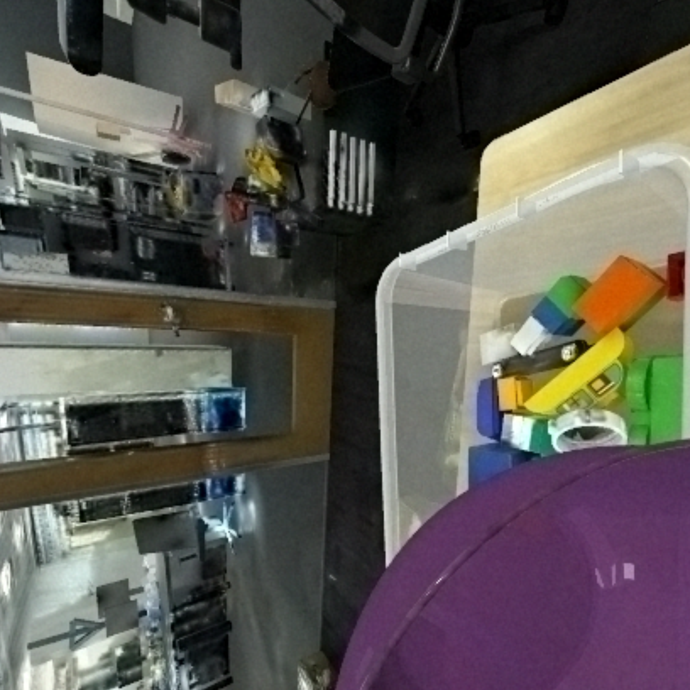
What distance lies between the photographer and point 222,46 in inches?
18.83

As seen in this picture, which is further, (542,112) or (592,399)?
(542,112)

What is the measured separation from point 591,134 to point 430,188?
4.895ft

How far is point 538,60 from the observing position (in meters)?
1.40

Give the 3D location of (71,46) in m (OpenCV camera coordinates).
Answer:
(-0.250, -0.263, 0.441)

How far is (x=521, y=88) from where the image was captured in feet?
4.75

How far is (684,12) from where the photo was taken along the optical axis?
0.35 metres

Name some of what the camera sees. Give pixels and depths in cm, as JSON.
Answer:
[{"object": "dark bar", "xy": [569, 350], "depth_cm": 32.3}, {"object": "orange toy", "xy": [616, 296], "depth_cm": 29.3}, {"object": "dark blue brick", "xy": [489, 405], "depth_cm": 39.2}]

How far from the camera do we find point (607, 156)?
1.175 ft

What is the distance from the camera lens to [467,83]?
165.7cm

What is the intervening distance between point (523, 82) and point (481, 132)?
18.4 centimetres

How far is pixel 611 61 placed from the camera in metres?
1.21

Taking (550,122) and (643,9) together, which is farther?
(643,9)

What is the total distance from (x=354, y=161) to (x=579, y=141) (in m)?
1.60

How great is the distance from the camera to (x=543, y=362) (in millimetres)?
351

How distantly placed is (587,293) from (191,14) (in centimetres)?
45.7

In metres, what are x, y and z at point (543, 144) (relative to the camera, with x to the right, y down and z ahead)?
(0.197, -0.180, 0.412)

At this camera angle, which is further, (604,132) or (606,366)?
(604,132)
